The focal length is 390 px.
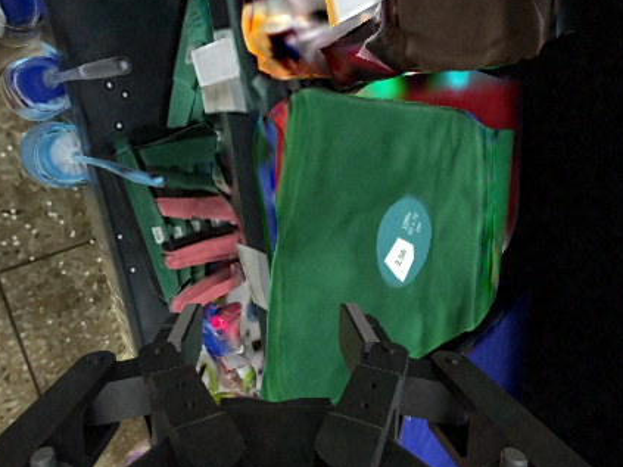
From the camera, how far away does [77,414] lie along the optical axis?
0.334 ft

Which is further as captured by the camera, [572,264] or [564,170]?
[572,264]

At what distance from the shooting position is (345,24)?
239 millimetres

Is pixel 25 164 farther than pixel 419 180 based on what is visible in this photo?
Yes

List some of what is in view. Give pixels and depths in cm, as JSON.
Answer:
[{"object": "light blue round container", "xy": [56, 146], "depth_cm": 58.2}]

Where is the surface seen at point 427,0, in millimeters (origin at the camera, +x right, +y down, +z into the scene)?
(66, -137, 228)

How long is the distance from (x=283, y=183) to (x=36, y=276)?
0.696 meters

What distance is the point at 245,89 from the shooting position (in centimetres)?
33.7

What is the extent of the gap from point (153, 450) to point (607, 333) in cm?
68.8

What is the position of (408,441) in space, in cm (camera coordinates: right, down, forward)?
(8.2, 18.3, 38.0)

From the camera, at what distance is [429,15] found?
0.233m

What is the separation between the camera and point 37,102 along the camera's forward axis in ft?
1.812

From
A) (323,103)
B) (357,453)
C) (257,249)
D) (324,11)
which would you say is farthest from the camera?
(257,249)

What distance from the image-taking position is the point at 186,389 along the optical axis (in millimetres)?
103

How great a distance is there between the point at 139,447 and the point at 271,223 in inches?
34.07

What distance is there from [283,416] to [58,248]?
0.771 metres

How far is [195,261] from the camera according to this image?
2.309 feet

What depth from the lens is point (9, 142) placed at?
23.96 inches
